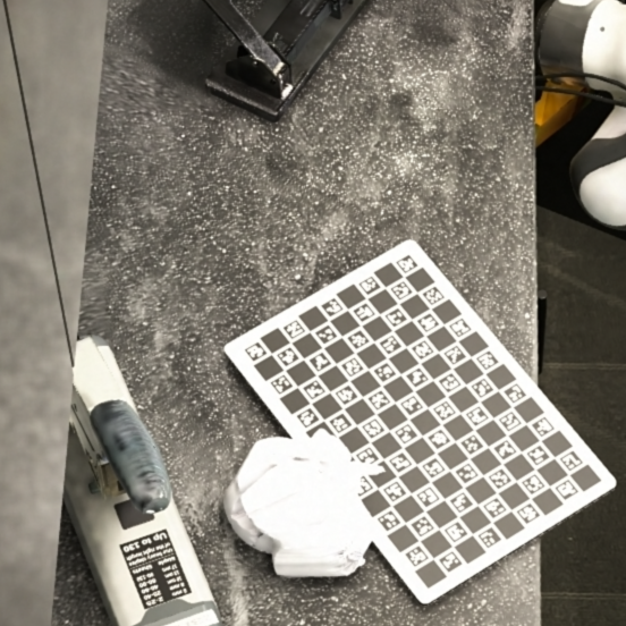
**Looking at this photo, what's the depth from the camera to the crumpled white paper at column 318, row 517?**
2.33 m.

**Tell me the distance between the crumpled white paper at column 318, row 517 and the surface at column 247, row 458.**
0.10 m.

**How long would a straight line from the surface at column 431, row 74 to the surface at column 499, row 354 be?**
0.32 m.

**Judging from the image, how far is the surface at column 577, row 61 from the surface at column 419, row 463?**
0.51 m.

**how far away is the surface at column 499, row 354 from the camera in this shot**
2.50 m.

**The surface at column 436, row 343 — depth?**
2.50 m.

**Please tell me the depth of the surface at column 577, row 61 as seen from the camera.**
2.75 m.

